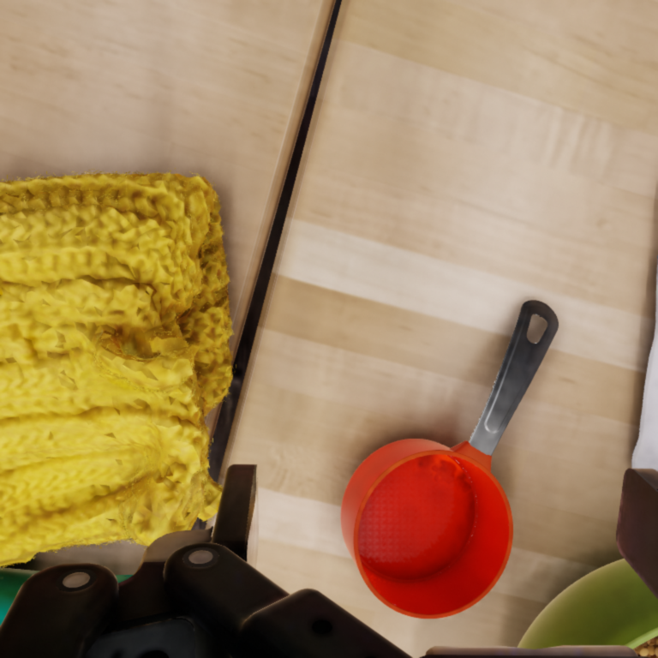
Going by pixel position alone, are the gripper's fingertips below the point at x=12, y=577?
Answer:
No.
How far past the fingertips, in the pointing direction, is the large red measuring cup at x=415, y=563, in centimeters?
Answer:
12.6 cm in the pointing direction.
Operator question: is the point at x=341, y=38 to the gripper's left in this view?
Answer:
yes
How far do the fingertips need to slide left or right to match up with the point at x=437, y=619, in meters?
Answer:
Just about 0.035 m right.
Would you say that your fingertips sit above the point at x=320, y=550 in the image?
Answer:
Yes.
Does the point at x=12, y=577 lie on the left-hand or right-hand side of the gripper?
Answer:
I'd say left.
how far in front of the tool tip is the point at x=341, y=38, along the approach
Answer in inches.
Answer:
5.5 in.
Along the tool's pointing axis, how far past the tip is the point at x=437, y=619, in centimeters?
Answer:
Around 14.4 cm to go.
